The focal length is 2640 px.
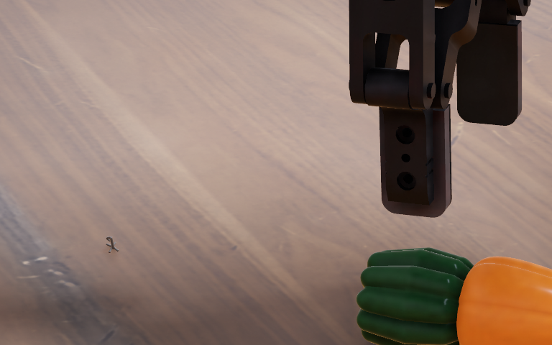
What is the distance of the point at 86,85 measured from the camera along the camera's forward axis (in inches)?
47.70

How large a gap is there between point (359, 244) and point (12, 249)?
137mm

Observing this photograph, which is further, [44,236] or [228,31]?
[228,31]

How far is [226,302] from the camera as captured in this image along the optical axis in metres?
0.983

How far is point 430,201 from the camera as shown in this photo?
0.852m

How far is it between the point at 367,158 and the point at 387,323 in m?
0.204

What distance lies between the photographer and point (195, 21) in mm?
1292

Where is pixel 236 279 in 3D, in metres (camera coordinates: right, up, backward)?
(-0.015, -0.041, -1.002)

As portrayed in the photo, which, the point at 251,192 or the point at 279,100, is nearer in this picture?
the point at 251,192

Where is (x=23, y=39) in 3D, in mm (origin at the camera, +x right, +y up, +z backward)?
(-122, 64, -1276)

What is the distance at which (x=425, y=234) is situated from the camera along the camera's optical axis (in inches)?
40.79

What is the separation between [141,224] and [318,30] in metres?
0.245

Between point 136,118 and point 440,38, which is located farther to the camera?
point 136,118

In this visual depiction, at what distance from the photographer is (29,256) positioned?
1030 mm

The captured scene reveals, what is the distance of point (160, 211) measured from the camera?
1.068 meters

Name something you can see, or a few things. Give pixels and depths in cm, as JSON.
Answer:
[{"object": "toy carrot", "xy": [489, 324], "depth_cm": 90.1}]

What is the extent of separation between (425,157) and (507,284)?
0.080 metres

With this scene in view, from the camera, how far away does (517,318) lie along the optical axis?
899 millimetres
